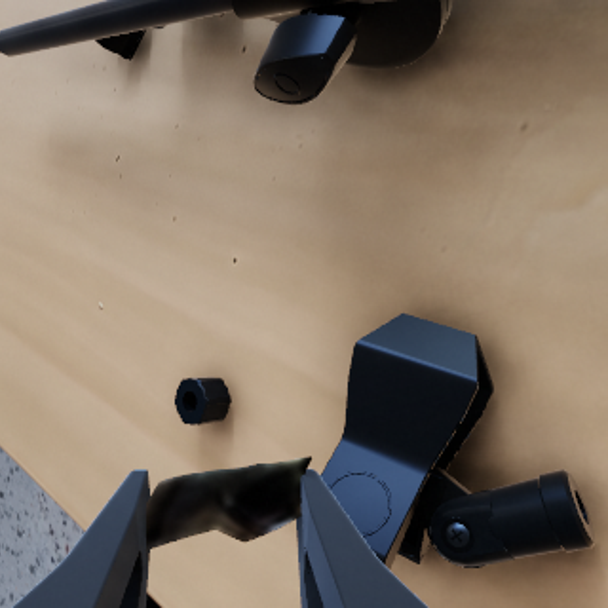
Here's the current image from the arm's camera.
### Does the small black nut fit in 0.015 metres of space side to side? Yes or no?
no

